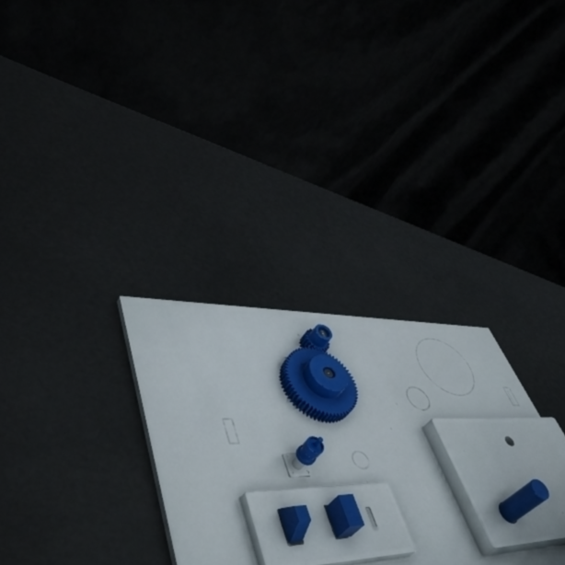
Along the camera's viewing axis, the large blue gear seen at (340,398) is fifty-five centimetres out.
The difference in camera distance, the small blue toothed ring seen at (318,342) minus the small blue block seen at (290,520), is thirteen centimetres.
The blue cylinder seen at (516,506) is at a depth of fifty-three centimetres.
